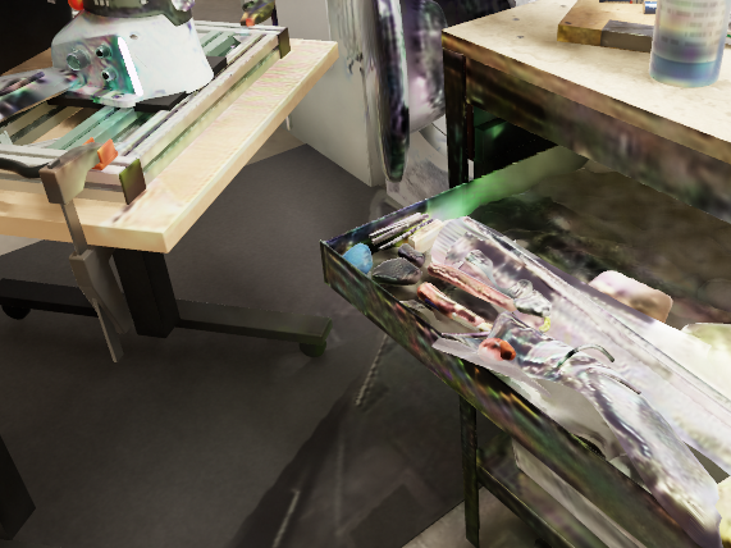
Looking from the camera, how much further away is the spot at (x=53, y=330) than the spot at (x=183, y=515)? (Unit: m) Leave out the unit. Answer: 0.49
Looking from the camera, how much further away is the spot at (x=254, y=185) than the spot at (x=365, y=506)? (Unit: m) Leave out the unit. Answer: 1.03
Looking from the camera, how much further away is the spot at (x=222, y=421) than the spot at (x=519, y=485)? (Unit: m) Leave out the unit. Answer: 0.48
